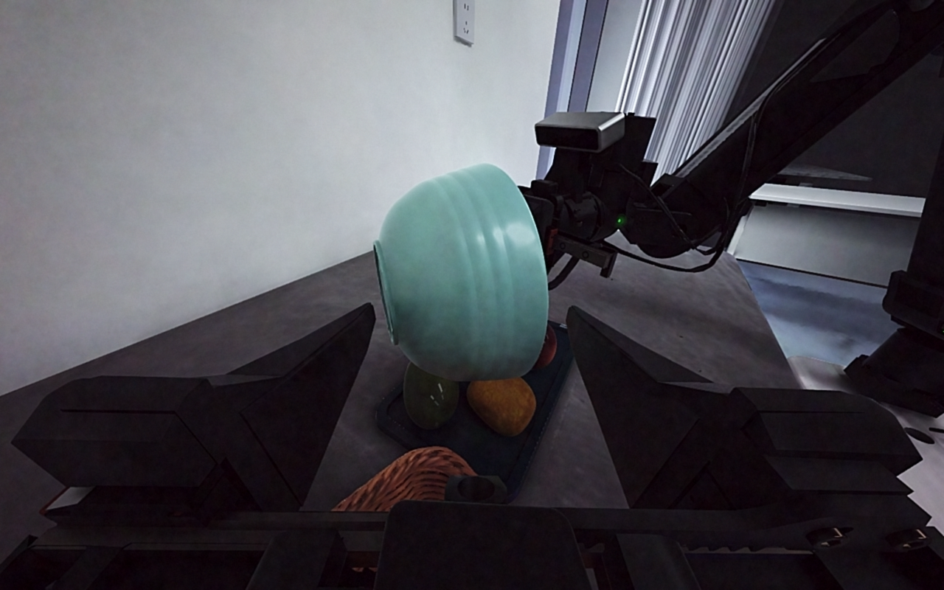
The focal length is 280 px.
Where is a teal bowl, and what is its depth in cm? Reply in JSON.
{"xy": [464, 268], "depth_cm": 10.4}
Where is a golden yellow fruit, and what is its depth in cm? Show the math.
Position in the image: (501, 406)
Edges: (474, 410), (536, 405)
Span in pixels = √((536 - 474)² + (410 - 405)²) = 62 px
Real span ≈ 6.1 cm
Depth = focal length × real span / span in pixels = 280 × 6.1 / 62 = 27.5 cm
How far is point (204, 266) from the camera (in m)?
0.420
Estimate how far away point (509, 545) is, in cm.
2.8
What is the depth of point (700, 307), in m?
0.505
